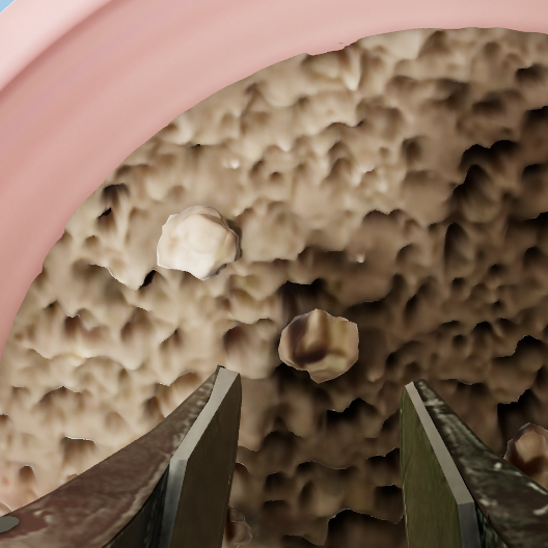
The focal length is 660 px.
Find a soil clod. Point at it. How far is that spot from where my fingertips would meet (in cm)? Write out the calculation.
Where the fingertips would meet: at (319, 370), depth ≈ 14.1 cm
Soil clod: at (311, 348), depth ≈ 16.4 cm
Forward = object depth - fingertip depth = 16.4 - 14.1 = 2.3 cm
Right of the fingertips ≈ -0.2 cm
Down from the fingertips ≈ -0.4 cm
Straight-line distance = √(forward² + right² + down²) = √(2.3² + (-0.2)² + (-0.4)²) = 2.3 cm
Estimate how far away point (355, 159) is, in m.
0.177
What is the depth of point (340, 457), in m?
0.183
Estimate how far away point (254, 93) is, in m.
0.177
